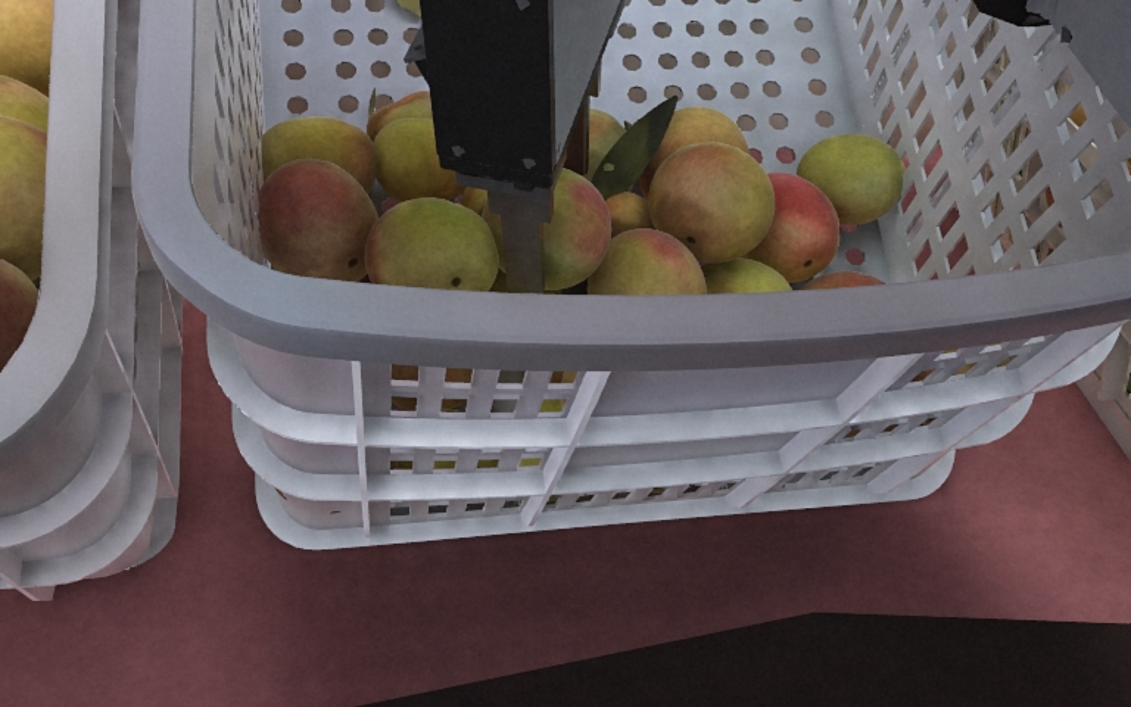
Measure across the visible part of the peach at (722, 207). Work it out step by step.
Actual span ≈ 5.9 cm
Endpoints: (663, 162), (763, 238)
Span in pixels = √((763 − 663)² + (238 − 162)²) = 126 px
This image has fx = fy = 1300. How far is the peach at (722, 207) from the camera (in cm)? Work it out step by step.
Distance = focal length × actual span / span in pixels = 1300 × 5.9 / 126 = 60.9 cm
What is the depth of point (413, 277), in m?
0.555
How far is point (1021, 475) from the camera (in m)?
0.658
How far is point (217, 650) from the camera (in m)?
0.542
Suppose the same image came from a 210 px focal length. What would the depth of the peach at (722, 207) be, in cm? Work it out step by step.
Distance = focal length × actual span / span in pixels = 210 × 5.9 / 126 = 9.8 cm
